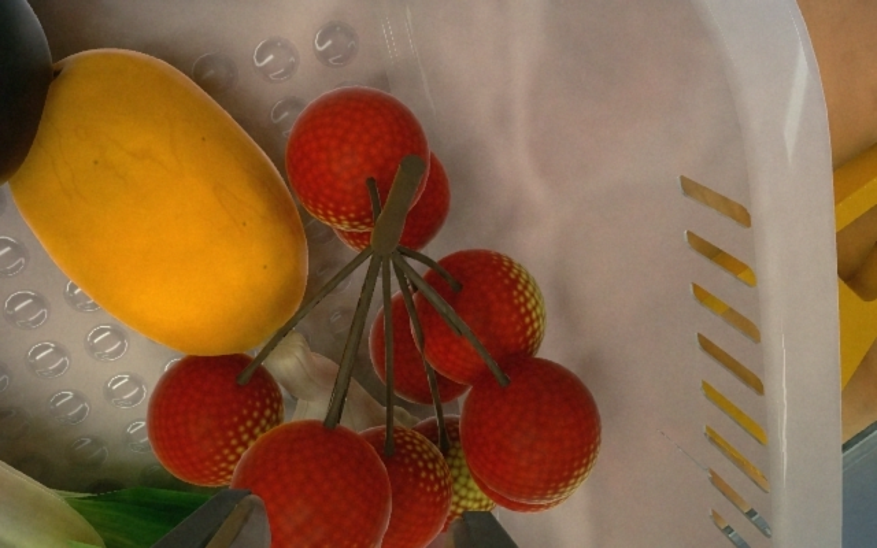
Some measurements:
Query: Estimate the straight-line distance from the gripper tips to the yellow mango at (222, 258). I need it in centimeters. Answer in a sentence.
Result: Distance from the claw tips to the yellow mango is estimated at 12.9cm.
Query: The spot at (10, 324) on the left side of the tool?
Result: yes
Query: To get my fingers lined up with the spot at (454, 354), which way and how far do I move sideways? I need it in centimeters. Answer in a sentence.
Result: Compared with the fingertips, the spot at (454, 354) sits off to the side by 1.4cm right.
